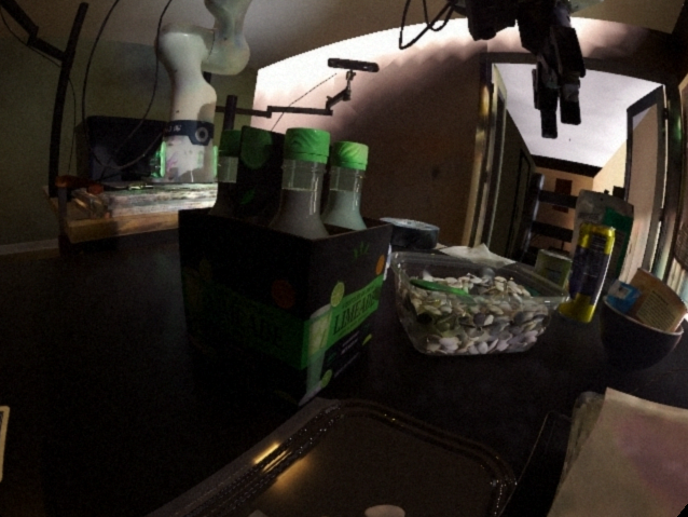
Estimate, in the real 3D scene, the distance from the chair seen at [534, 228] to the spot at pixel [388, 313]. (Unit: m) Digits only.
0.972
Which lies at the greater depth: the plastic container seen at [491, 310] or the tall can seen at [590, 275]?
tall can
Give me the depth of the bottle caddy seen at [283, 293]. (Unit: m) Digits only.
0.149
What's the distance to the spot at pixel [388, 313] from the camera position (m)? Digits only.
0.333
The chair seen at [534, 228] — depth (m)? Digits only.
0.994
